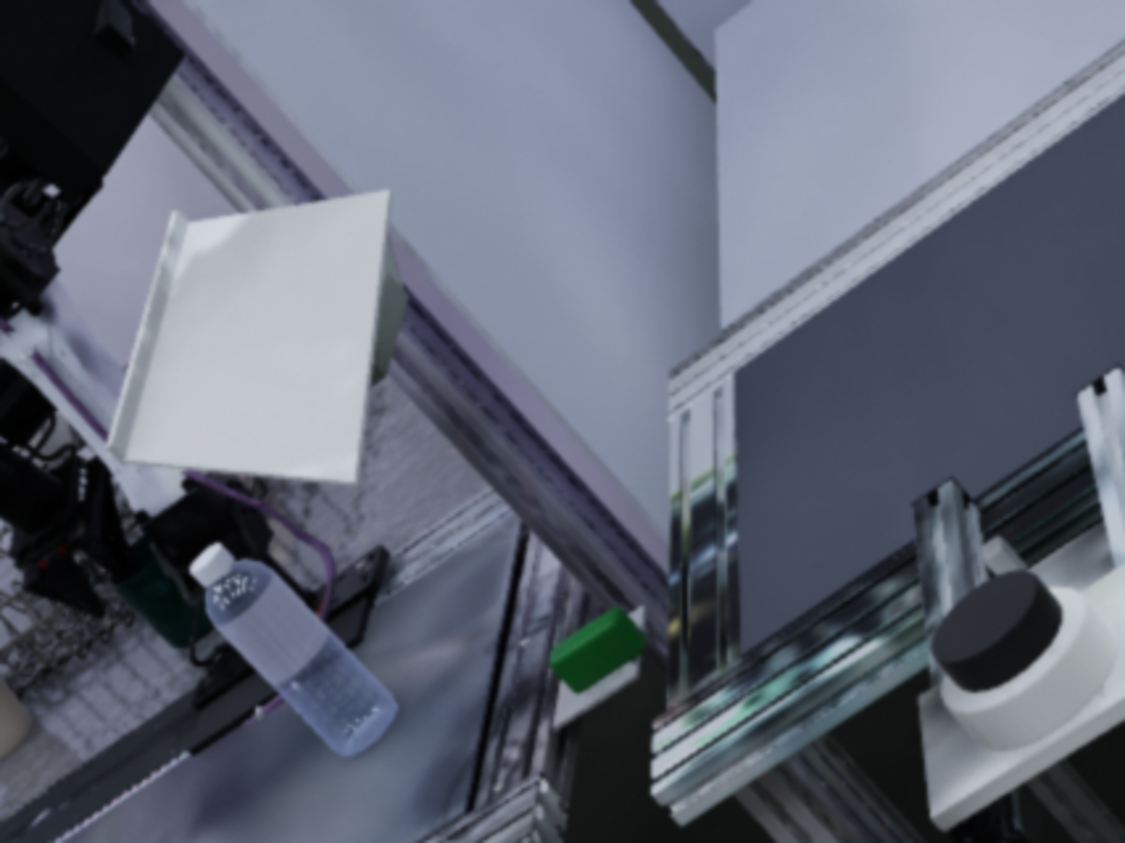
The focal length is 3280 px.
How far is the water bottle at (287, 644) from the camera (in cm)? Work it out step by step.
Actual span ≈ 18.4 cm
Edges: (201, 553), (376, 737)
Span in pixels = √((376 − 201)² + (737 − 553)²) = 254 px
Depth = focal length × actual span / span in pixels = 3280 × 18.4 / 254 = 237.6 cm
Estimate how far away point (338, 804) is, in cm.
232.2
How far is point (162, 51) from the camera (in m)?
2.08
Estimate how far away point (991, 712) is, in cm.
162.3
